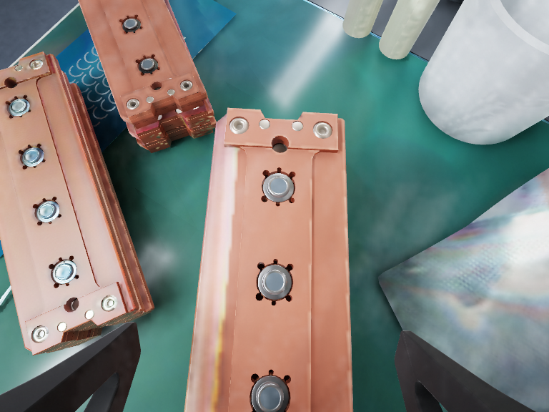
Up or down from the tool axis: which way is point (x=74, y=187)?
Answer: up
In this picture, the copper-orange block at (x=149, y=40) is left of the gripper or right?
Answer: left
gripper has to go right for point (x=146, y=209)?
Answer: no
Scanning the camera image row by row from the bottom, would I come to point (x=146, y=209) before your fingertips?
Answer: no
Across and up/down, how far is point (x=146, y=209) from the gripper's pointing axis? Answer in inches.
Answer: left by 3.8 inches and down by 0.4 inches
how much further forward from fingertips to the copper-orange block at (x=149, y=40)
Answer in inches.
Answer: approx. 7.0 inches
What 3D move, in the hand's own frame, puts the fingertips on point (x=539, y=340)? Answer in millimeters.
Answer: right by 159 millimeters, down by 63 millimeters and forward by 63 millimeters
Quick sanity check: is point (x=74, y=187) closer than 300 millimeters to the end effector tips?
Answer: yes
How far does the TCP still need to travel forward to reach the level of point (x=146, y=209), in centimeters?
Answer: approx. 14.1 centimeters
